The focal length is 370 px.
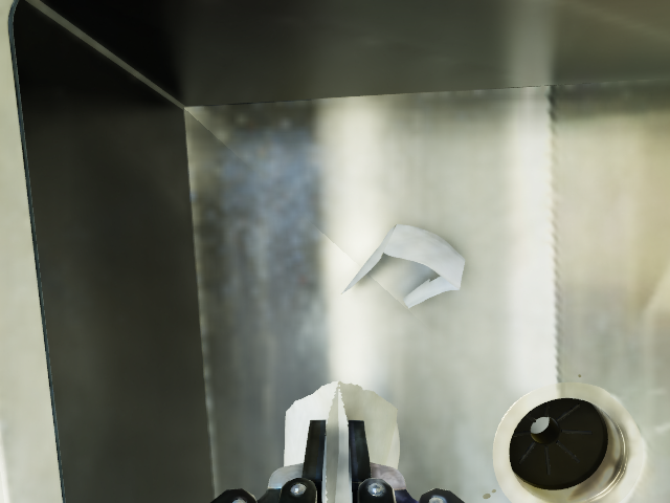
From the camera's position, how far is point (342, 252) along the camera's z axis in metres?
0.275

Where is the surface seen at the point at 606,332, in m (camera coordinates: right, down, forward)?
(0.203, 0.061, 0.276)

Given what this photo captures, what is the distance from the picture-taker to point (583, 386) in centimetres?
28.1

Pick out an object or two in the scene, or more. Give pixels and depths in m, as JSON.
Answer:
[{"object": "paper napkin", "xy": [415, 246], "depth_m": 0.245}]

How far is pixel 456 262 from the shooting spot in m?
0.248

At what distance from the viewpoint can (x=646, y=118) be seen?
0.854 feet

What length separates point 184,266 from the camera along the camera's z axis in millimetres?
258

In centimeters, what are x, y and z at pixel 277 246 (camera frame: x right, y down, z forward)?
(-4.2, -0.4, 27.5)

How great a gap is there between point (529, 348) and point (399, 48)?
22.8cm

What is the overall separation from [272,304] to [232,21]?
18.3 cm

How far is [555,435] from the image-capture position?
0.320 m

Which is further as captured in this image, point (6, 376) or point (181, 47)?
point (181, 47)

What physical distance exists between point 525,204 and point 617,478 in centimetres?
22.6

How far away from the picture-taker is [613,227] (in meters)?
0.269

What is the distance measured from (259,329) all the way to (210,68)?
17.7 centimetres

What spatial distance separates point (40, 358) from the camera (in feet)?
0.435

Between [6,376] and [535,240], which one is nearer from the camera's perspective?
[6,376]

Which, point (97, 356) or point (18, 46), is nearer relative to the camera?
point (18, 46)
